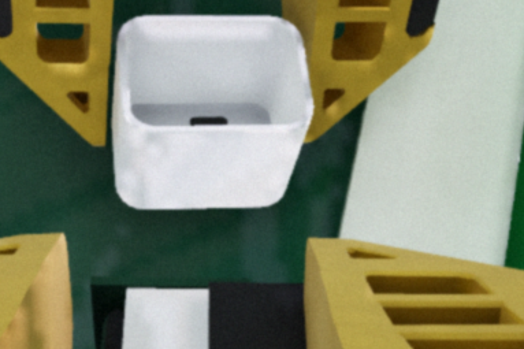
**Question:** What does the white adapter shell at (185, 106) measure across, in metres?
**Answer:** About 0.041 m, judging by the image.

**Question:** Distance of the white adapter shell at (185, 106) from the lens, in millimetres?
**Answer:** 268 mm from the camera.

